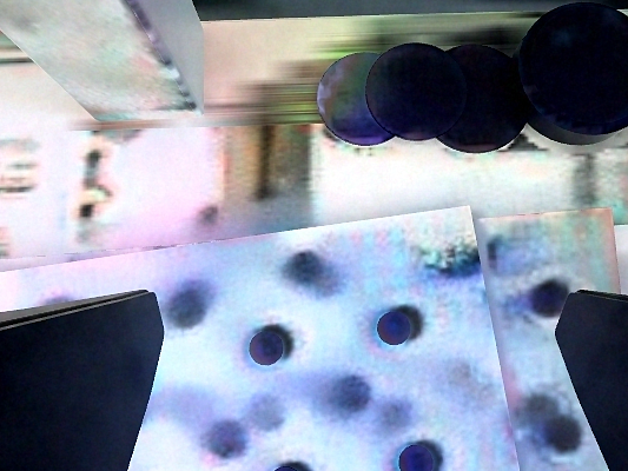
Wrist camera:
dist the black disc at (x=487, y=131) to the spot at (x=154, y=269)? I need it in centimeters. 15.0 centimeters or so.
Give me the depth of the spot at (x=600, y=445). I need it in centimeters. The camera is 10.1 centimeters from the spot at (x=600, y=445).
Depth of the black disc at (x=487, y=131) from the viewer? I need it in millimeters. Approximately 271 millimeters.
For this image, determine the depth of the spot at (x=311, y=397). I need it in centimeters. 24.6 centimeters from the camera.
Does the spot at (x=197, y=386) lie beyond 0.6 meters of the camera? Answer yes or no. No
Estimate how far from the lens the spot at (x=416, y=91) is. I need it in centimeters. 27.2 centimeters, roughly.
